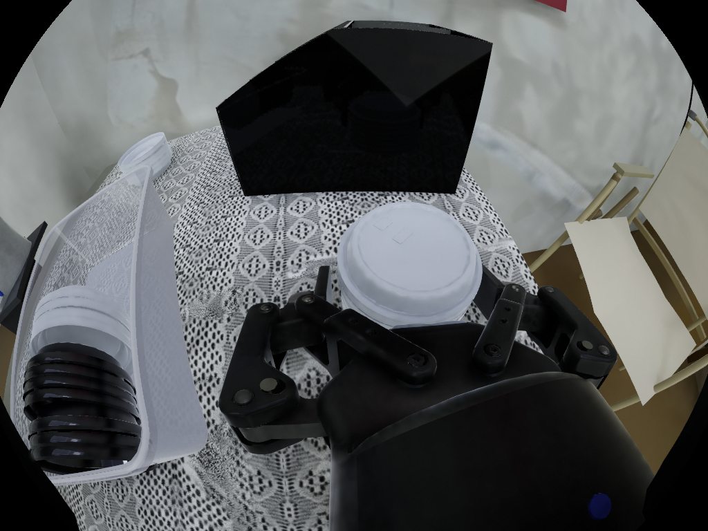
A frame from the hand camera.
Query: How do I reposition the tool tip sideways and up or down so it's aimed at the black organizer @ <353, 97>? Round it. Reply in plain English.
Result: Correction is 0.03 m to the left and 0.11 m up.
Query: In a straight line, how far is pixel <341, 164> from the fingertips? Round it. Reply in plain English.
Result: roughly 0.11 m
Query: What direction, left or right, puts the gripper in line with pixel <366, 69>? Reply in plain English.
Result: Hmm, left.
Query: How far away from the viewer does the black organizer @ <353, 97> sit? Round it. Reply in plain English.
Result: The camera is 0.17 m from the black organizer @ <353, 97>.
Query: how far left right up down to get on pixel <265, 170>
Round it. Reply in plain English.
Result: Roughly 0.11 m to the left and 0.06 m up.
